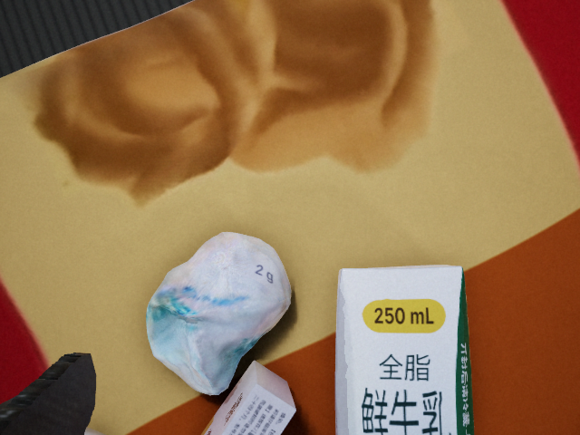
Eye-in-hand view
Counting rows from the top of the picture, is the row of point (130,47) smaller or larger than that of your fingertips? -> smaller
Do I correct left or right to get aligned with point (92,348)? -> left
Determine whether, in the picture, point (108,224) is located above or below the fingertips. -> above
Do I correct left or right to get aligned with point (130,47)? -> left
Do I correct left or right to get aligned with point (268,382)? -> left
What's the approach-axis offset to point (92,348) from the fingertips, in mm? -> 141mm
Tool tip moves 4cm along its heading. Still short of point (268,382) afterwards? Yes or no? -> yes
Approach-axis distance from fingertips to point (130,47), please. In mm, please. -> 192mm
